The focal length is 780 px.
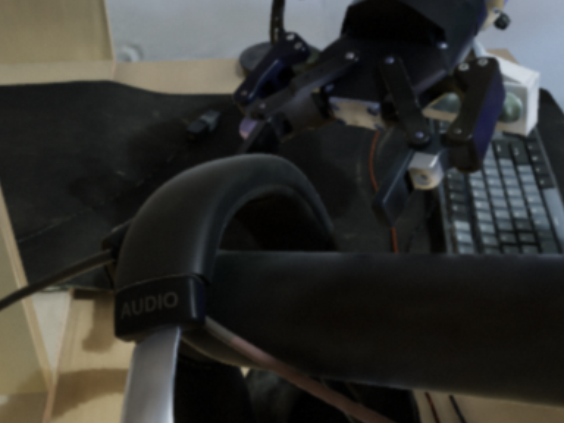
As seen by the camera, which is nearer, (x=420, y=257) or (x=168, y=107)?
(x=420, y=257)

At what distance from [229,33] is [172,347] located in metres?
1.249

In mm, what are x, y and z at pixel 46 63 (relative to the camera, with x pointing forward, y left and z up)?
(1076, 320, 200)

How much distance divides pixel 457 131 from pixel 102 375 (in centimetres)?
38.8

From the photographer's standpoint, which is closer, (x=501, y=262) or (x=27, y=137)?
(x=501, y=262)

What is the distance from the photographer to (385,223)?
0.384 meters

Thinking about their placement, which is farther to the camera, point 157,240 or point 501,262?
point 157,240

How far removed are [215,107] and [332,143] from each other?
17.0 centimetres

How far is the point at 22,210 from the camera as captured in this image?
2.572ft

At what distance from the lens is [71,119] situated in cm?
93.1

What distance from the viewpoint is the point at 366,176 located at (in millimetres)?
868

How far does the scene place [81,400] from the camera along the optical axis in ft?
2.023

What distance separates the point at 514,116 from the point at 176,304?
0.312 m

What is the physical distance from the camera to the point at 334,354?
242 millimetres

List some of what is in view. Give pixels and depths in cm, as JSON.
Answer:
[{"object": "black cable", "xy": [82, 265], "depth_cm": 32.9}]

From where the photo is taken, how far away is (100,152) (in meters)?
0.874

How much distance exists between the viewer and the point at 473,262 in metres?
0.223

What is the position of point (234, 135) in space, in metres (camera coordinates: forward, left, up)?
(0.943, 0.057, 0.091)
